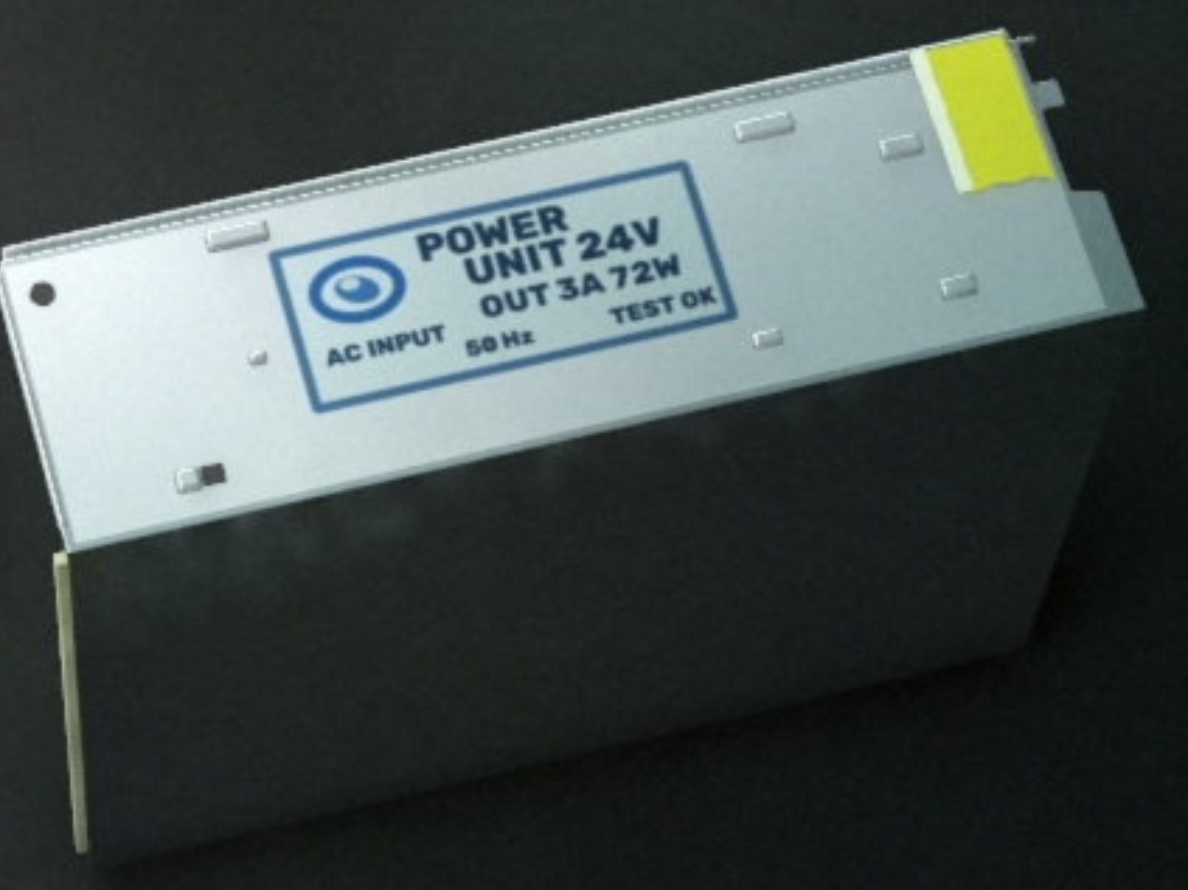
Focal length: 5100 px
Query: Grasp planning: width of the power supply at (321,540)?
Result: approx. 5.0 inches
